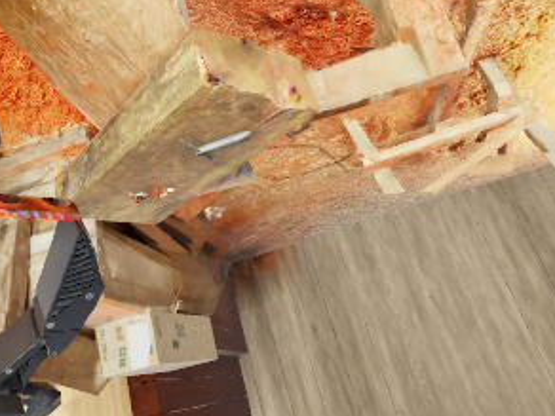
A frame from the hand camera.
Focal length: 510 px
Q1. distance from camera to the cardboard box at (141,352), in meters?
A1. 1.871 m.

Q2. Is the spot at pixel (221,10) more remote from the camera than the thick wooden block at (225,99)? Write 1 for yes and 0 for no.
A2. 1

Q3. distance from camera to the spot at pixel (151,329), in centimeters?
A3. About 186.8 cm.

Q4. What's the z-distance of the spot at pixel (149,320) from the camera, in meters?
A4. 1.874 m or so.

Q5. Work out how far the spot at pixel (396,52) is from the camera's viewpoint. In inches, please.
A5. The depth is 37.2 in.

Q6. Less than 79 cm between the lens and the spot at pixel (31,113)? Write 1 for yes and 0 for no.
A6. 0

